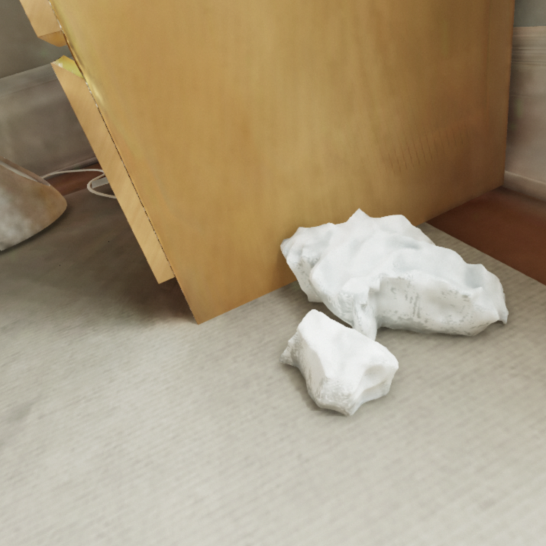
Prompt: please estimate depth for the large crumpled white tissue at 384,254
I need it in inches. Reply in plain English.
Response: Estimated at 14.0 inches.

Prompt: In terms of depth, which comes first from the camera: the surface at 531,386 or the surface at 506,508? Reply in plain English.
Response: The surface at 506,508 sits closer.

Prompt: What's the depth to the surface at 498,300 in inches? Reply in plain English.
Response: I'd estimate 14.2 inches.

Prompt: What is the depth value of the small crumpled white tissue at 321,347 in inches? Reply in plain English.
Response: Roughly 12.4 inches from the viewpoint.

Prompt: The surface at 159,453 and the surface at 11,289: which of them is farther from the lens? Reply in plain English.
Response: The surface at 11,289, by depth.

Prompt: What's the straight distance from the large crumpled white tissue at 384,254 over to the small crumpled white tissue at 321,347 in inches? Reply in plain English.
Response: roughly 4.1 inches

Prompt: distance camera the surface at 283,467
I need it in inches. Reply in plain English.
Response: Approximately 11.9 inches.

